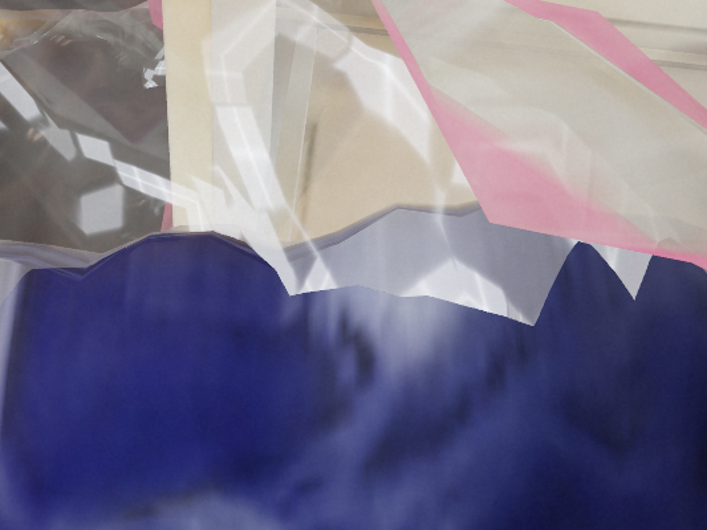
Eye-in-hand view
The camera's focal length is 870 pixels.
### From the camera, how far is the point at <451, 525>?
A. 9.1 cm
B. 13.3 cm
A

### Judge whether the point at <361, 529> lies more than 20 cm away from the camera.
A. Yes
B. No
B

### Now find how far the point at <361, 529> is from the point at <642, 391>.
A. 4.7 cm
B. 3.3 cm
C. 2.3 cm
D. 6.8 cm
B

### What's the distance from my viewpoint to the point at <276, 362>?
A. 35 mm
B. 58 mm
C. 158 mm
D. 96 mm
D

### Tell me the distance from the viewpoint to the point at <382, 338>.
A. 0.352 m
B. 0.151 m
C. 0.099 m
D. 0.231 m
C

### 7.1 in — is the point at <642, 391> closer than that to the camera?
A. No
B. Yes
B

